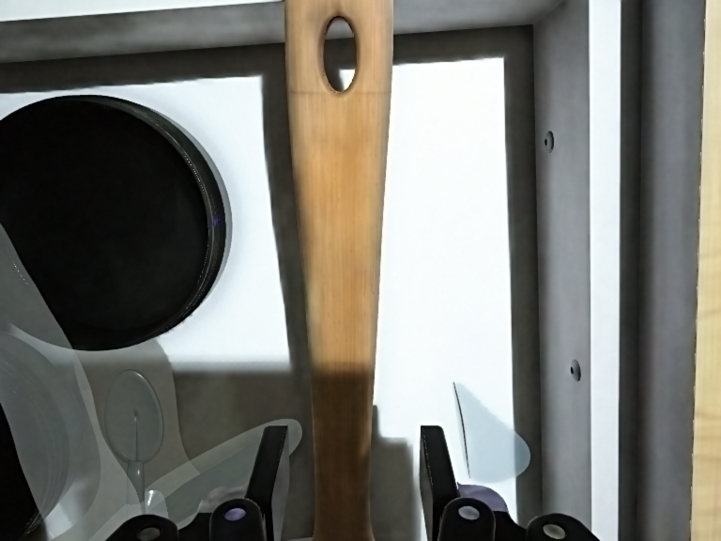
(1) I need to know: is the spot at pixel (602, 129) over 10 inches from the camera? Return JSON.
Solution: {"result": false}
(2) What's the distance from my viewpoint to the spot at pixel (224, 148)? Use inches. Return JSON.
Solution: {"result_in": 9.0}
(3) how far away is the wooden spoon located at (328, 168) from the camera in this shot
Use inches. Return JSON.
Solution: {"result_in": 6.7}
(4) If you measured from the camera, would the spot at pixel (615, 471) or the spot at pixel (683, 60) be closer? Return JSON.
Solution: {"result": "spot at pixel (683, 60)"}
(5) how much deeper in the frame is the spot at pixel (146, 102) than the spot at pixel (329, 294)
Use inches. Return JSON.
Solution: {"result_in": 1.7}
